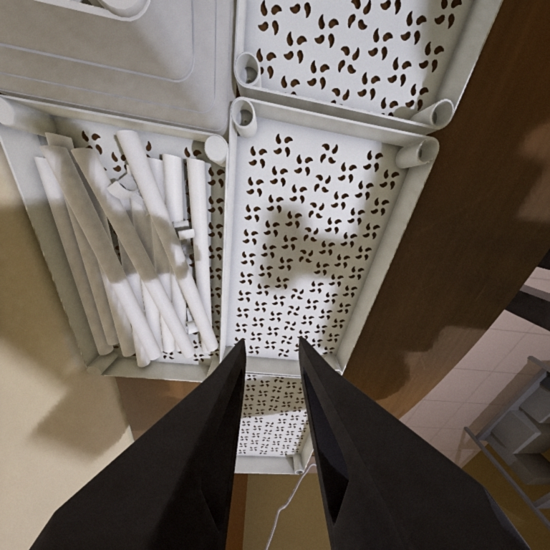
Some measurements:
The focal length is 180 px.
How far is the white tray at pixel <473, 16> to pixel <233, 108>? In millimeters, please. -> 222 millimeters
The white rod at pixel <200, 318> — depth? In millimeters, please. -> 239 millimeters
How far into the scene is pixel <222, 488>, counting from the camera? In millimeters, please. -> 65 millimeters
The white tray at pixel <473, 16> is how far from the camera? In millimeters, please. -> 155 millimeters
At what distance from the camera does pixel <165, 531> appear? In millimeters, please. -> 30 millimeters
